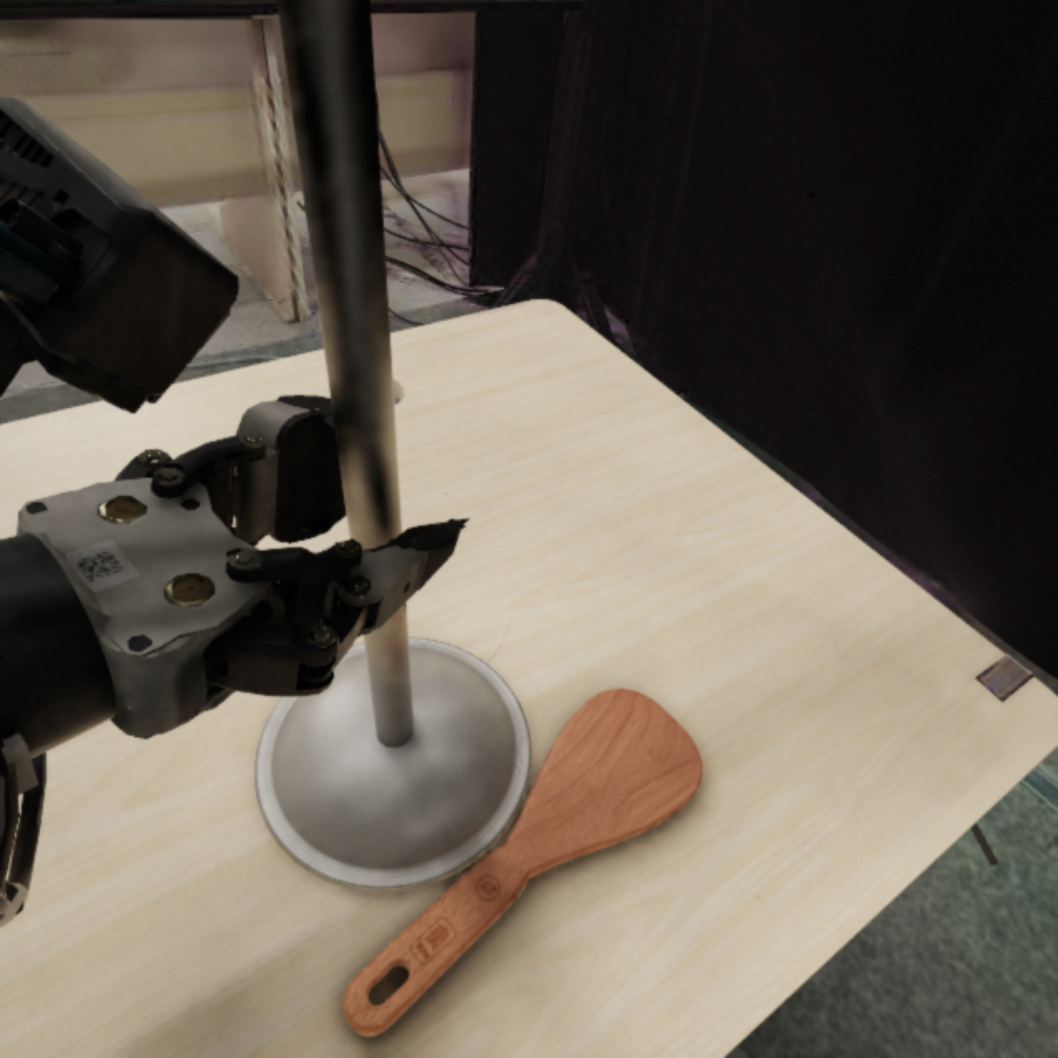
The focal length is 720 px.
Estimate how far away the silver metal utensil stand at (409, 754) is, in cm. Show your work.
Real span ≈ 14.8 cm
Endpoints: (284, 852), (505, 681)
Span in pixels = √((505 - 284)² + (852 - 681)²) = 279 px
Depth = focal length · real span / span in pixels = 720 · 14.8 / 279 = 38.2 cm
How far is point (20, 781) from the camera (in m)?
0.175
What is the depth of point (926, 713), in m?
0.449
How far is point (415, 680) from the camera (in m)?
0.412
